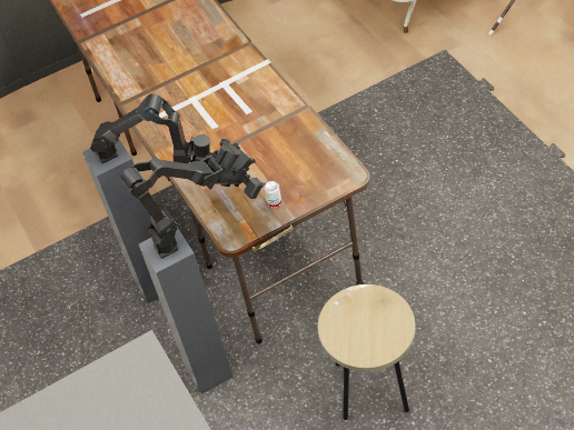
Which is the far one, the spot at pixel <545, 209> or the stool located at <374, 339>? The spot at pixel <545, 209>, I'd say.
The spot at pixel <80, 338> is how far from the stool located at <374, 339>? That's roughly 4.4 feet.
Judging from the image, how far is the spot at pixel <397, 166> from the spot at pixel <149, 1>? About 4.3 feet apart.
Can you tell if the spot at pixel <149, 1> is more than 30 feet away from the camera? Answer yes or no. No
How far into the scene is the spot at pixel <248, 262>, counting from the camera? Looks like 13.9 feet.
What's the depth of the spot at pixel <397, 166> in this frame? Maybe 14.6 feet.
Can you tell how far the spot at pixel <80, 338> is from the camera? Looks like 13.4 feet.
